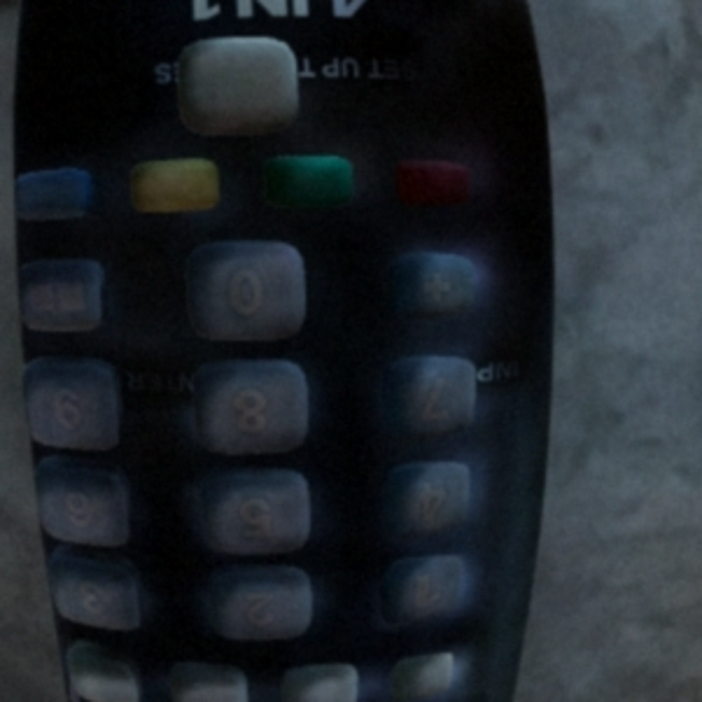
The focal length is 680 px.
Input: I want to know how far the black remote control @ <383, 334> is from the camera. I need it in millimeters.
Output: The depth is 48 mm.
Input: What's the range from the camera to the surface at <665, 416> (millimeters)?
Output: I'd say 117 mm.
Input: What distance is the surface at <462, 33> from the camera at (millimeters)?
Output: Estimated at 46 mm.
Input: Taking the surface at <318, 588> as the closer one, how much farther is the surface at <637, 40> (millimeters)?
Output: It's 56 mm deeper.
Input: I'm checking: the surface at <544, 371> further than 120 mm from the camera?
Output: No
Input: Tell me how far into the scene the surface at <155, 99> sits, measured from the camera. I need it in millimeters.
Output: 43 mm or so.
Input: Judge whether the surface at <323, 187> lies more than 90 mm away from the camera.
Output: No
Input: Measure the black remote control @ <383, 334> to the surface at <155, 99>, straight line. I need it in millimeters.
Output: Just about 23 mm.
